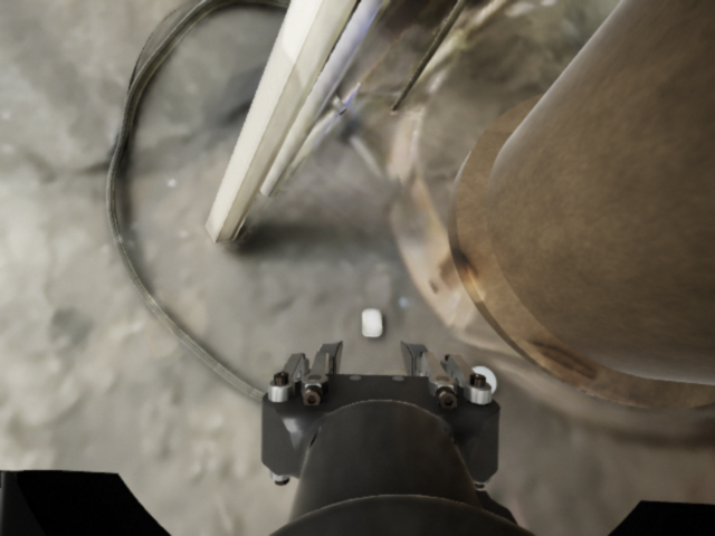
Can you measure the cable at (x=127, y=117) to the long cream strip at (x=278, y=112)?
A. 10.4 centimetres
B. 21.3 centimetres
C. 43.8 centimetres
D. 5.1 centimetres
Answer:
B. 21.3 centimetres
distance from camera to the long cream strip at (x=278, y=112)?
A. 99.0 centimetres
B. 57.1 centimetres
C. 33.0 centimetres
D. 19.0 centimetres
Answer:
D. 19.0 centimetres
Judging by depth only, is point (x=308, y=470) nearer to the viewer than the cable at (x=127, y=117)?
A. Yes
B. No
Answer:
A. Yes
What's the depth of point (x=445, y=390) in this frame?
A. 11.0 centimetres
B. 2.5 centimetres
C. 5.2 centimetres
D. 1.2 centimetres
Answer:
A. 11.0 centimetres
What's the range from the camera to point (x=403, y=394)?
A. 20.4 centimetres
B. 12.0 centimetres
C. 4.2 centimetres
D. 7.1 centimetres
Answer:
B. 12.0 centimetres
Estimate the distance from the camera to point (x=152, y=304).
A. 46.9 centimetres
B. 25.2 centimetres
Answer:
B. 25.2 centimetres
quick q: point (x=317, y=355) under 20 centimetres from the cam?
A. No
B. Yes
Answer:
B. Yes
Find the real distance, not the image one, between point (x=463, y=409) and point (x=308, y=470).
A. 6.3 centimetres
B. 4.4 centimetres
Answer:
A. 6.3 centimetres
